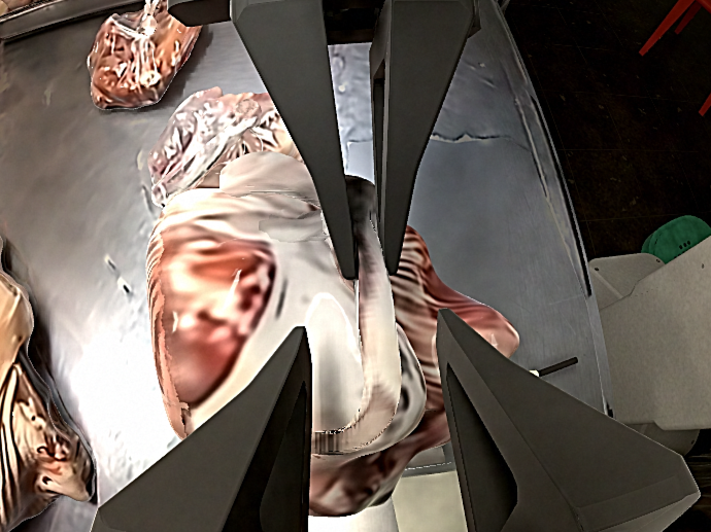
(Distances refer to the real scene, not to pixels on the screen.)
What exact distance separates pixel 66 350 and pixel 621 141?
1707 millimetres

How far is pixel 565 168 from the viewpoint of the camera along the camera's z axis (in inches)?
51.78

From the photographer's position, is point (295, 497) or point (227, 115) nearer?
point (295, 497)

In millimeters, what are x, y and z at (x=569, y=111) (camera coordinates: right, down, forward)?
(796, -558, 1398)

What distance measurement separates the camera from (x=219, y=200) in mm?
161

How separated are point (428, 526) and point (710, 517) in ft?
1.145

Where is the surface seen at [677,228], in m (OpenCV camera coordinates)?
(0.889, -0.078, 0.967)

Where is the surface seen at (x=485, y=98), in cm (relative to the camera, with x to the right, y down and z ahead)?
(13.9, -17.7, 42.3)

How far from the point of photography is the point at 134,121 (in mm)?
415

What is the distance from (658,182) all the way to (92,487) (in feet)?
5.715

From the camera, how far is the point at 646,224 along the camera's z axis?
1.245m

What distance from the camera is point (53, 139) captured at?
411 millimetres

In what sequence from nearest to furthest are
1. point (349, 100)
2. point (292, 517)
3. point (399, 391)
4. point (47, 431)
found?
point (292, 517) < point (399, 391) < point (47, 431) < point (349, 100)

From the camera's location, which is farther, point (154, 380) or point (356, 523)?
point (154, 380)

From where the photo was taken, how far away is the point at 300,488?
9.4 cm

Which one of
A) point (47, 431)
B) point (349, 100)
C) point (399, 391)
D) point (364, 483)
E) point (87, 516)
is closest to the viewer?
point (399, 391)

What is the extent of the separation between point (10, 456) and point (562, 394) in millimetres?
351

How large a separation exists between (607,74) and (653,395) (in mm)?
1596

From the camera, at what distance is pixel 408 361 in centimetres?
14.0

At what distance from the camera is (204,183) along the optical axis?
0.181 metres

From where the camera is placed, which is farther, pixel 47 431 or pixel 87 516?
pixel 87 516

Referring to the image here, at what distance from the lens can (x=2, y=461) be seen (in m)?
0.222

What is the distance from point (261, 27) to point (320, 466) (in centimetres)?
14.5
